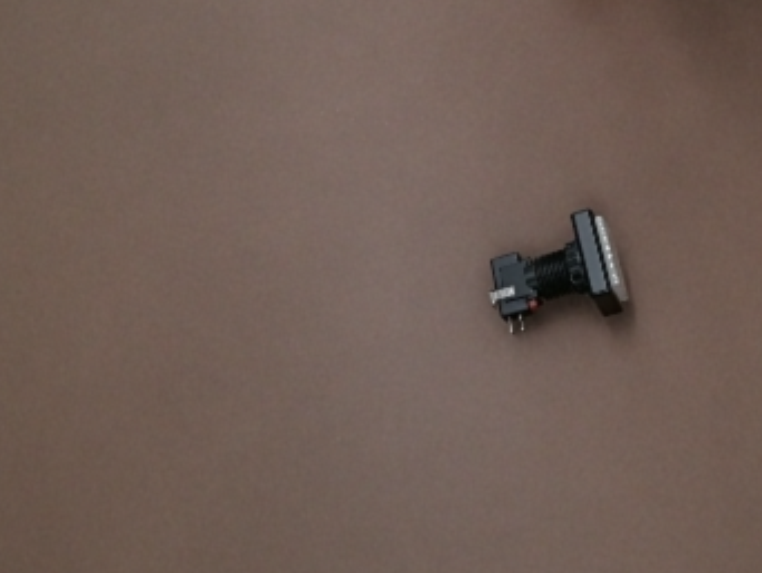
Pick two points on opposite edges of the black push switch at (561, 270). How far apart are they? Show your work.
True size ≈ 6.8 cm
Opposite edges: (490, 289), (616, 257)
Size in pixels = √((616 - 490)² + (289 - 257)²) = 130 px
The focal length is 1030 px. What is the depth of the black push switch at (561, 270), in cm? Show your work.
Distance = focal length · true size / size in pixels = 1030 · 6.8 / 130 = 53.9 cm
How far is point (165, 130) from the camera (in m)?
0.617
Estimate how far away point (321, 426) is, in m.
0.519
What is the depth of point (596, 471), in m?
0.493
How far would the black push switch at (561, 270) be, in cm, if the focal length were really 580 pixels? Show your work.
Distance = focal length · true size / size in pixels = 580 · 6.8 / 130 = 30.3 cm
